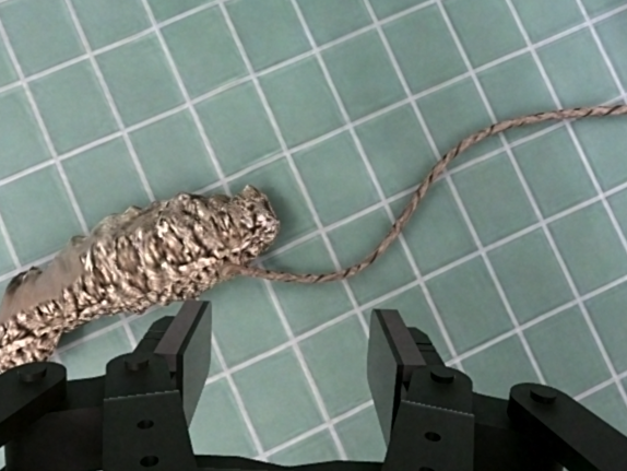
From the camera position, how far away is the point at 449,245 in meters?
0.309

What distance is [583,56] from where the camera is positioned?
12.62 inches

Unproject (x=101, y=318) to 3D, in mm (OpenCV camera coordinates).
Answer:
(-112, 44, 290)

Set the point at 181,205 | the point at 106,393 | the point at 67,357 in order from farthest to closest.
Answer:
1. the point at 67,357
2. the point at 181,205
3. the point at 106,393

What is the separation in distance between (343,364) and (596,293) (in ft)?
0.488

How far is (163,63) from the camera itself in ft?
0.982

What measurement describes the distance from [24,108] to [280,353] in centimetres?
19.0

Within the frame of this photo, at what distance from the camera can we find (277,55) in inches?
12.02

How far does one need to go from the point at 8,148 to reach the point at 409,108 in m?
0.219

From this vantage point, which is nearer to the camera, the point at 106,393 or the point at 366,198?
the point at 106,393

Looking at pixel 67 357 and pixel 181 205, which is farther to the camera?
pixel 67 357

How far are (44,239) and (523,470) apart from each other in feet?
0.858

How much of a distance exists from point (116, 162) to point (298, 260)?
0.368 ft

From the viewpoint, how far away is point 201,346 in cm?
14.2

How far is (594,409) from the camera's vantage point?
12.25 inches

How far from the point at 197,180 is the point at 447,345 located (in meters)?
0.164

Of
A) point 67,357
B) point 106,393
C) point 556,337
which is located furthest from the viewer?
point 556,337

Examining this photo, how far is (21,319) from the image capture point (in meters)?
0.254

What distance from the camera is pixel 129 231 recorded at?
0.834 ft

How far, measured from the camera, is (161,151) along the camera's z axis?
297 millimetres

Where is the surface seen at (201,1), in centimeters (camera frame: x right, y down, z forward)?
(-6.3, -13.0, 30.2)

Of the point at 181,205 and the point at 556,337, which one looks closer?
the point at 181,205

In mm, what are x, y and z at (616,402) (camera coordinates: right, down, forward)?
(168, 92, 313)
